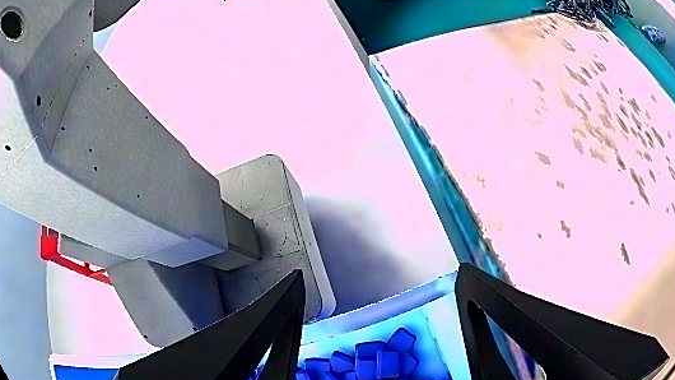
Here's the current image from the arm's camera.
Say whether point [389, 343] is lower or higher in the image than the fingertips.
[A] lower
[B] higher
A
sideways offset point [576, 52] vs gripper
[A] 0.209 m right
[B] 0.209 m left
A
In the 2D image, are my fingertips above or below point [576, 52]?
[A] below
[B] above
A
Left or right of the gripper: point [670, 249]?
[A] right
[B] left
A
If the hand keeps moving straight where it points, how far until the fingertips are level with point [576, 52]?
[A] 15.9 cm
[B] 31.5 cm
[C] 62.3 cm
A
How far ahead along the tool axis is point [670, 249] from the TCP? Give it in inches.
0.4 in
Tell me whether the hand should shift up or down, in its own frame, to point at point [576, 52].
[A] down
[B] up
B
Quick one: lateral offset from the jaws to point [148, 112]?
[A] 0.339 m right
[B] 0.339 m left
B
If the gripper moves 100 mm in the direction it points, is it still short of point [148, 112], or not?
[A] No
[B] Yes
B
